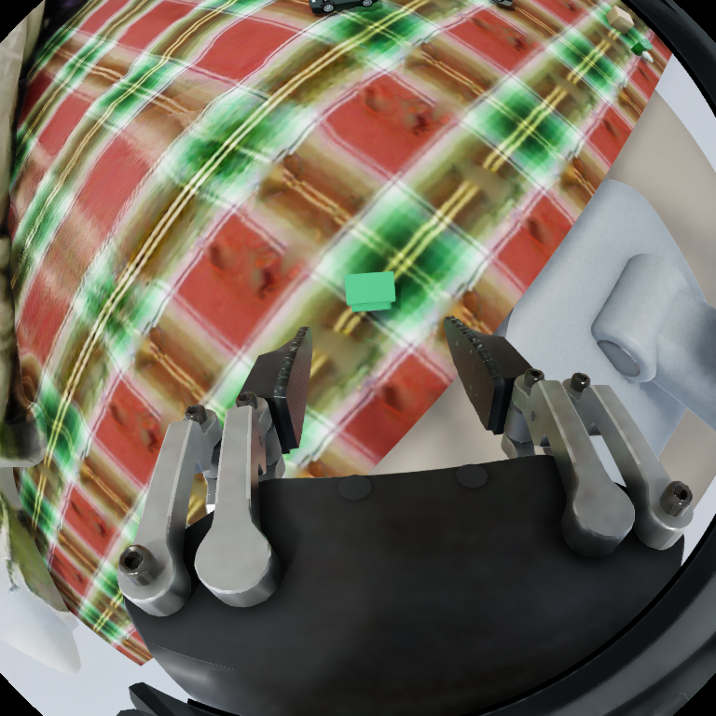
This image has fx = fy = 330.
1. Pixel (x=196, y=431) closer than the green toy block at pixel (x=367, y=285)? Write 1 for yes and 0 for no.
1
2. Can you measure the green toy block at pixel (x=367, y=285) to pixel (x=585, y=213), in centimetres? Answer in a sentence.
Taking depth into account, the green toy block at pixel (x=367, y=285) and pixel (x=585, y=213) are 54.4 cm apart.
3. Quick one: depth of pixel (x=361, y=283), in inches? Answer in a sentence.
Relative to the camera, pixel (x=361, y=283) sits at a depth of 7.3 in.
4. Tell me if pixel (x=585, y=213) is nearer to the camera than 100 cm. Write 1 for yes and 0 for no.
1
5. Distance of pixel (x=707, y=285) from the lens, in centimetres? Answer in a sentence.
From where the picture was taken, pixel (x=707, y=285) is about 70.1 cm away.
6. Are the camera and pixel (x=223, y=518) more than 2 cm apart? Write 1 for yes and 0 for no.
1
